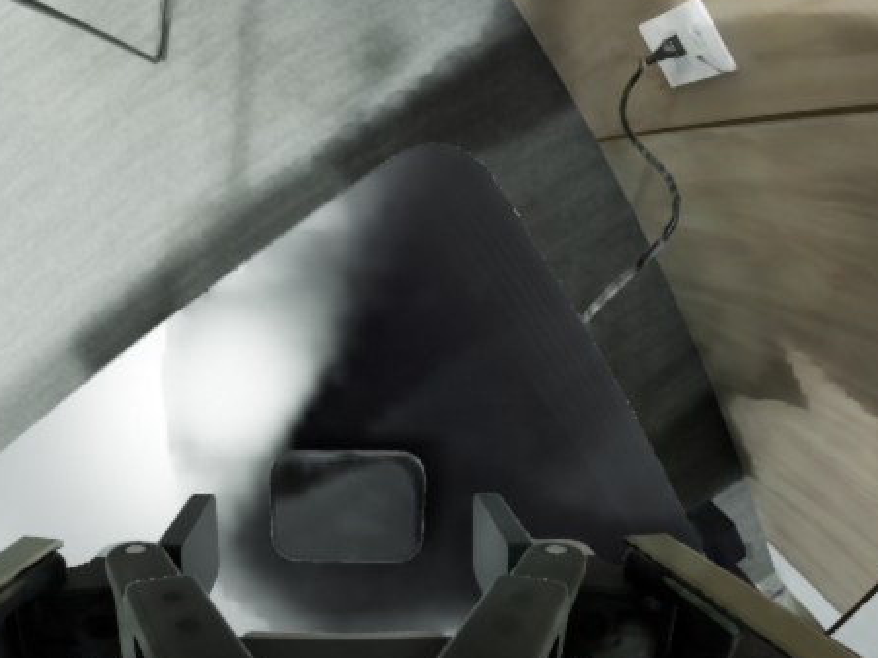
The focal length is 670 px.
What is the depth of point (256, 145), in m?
1.058
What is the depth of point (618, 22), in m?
0.713
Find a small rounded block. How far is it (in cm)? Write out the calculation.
Location: (310, 499)
Opposite edges: (271, 506), (423, 506)
Size in pixels = 423 - 271 = 152 px
Actual size ≈ 4.1 cm
Distance = focal length * actual size / size in pixels = 670 * 4.1 / 152 = 18.1 cm
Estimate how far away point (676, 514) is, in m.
0.184
